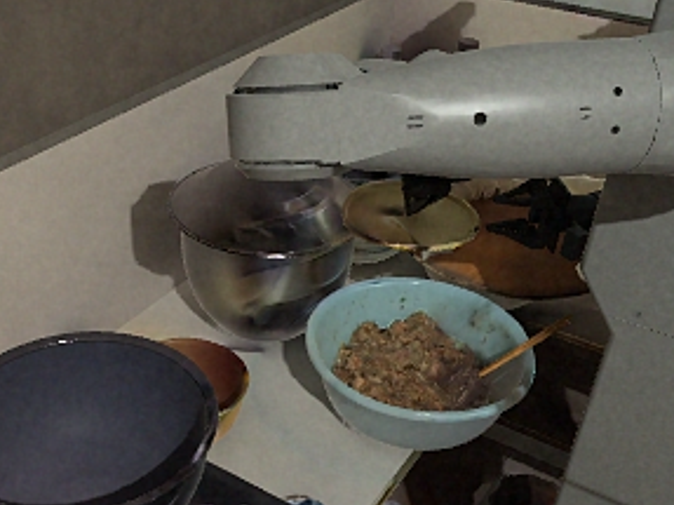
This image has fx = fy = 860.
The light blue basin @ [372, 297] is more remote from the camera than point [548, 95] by 2.5ft.
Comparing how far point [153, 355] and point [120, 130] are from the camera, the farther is point [120, 130].
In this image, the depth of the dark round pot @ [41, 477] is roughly 3.5ft.
